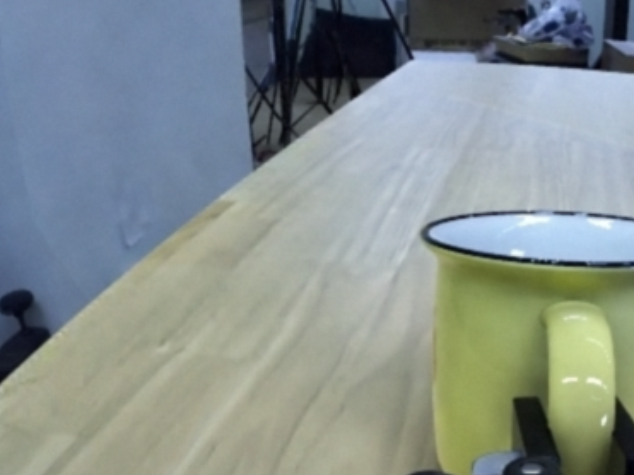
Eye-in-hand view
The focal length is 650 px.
Need the closer of the surface at (458, 212) and the surface at (178, 24) to the camera. -> The surface at (458, 212), by the look of it.
Of the two, the surface at (89, 118) and the surface at (470, 154), which one is farther back? -> The surface at (89, 118) sits farther back.
Check whether the distance from the camera to the surface at (16, 159) is below 800 millimeters. -> no
how far apart the surface at (178, 24) and the surface at (322, 183) -> My estimate is 1289 millimeters.
Using depth, how far is the surface at (458, 212) from the surface at (16, 159)? -> Close to 1009 millimeters.
Can you tell how far the surface at (265, 192) is from the camera? -> It's roughly 523 millimeters from the lens.
